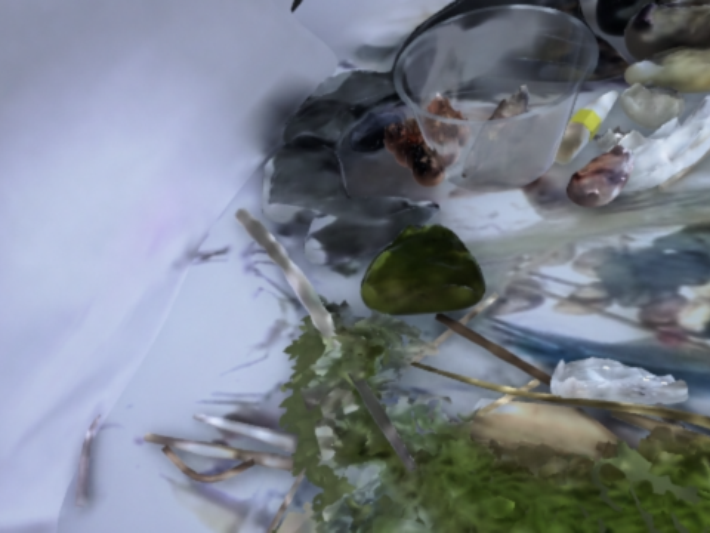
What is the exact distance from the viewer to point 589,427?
23.1 centimetres

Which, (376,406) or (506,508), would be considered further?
(376,406)

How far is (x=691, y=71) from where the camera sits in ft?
1.049

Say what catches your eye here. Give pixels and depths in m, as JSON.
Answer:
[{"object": "dark grey slate", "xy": [354, 99], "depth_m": 0.402}, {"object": "twig", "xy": [283, 440], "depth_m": 0.260}, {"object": "pebble", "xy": [580, 188], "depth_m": 0.302}]

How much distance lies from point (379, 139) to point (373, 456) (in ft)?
0.760

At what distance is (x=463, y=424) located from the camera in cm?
22.8

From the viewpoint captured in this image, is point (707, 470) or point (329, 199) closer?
point (707, 470)

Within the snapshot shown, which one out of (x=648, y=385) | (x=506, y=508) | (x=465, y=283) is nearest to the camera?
(x=506, y=508)

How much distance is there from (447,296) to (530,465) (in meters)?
0.091

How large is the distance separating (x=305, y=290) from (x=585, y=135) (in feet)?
0.684

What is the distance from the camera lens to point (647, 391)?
0.225m

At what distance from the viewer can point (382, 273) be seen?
0.289m

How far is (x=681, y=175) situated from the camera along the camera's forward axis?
0.976 feet

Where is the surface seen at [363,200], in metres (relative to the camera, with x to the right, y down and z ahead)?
(0.006, -0.044, 0.331)

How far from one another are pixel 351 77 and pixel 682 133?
0.244 metres

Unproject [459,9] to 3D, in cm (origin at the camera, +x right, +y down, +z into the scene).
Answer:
(9.0, -22.1, 42.5)

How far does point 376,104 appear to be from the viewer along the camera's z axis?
395 mm

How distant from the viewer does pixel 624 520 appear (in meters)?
0.188
